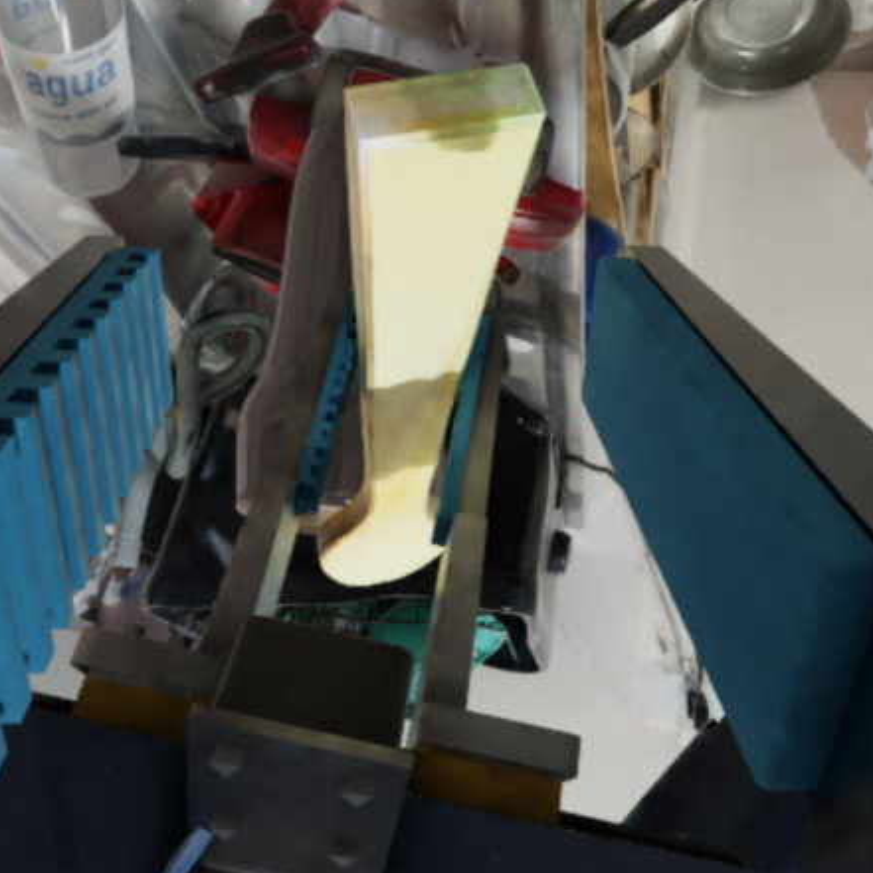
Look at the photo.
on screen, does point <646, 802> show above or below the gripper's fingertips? Below.
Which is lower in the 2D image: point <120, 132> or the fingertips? The fingertips.
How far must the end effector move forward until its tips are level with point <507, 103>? 4 cm.
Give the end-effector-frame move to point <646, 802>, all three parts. 12 cm to the right / 31 cm down / 19 cm forward.
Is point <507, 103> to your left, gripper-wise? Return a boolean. False
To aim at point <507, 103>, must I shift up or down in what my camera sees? Up.
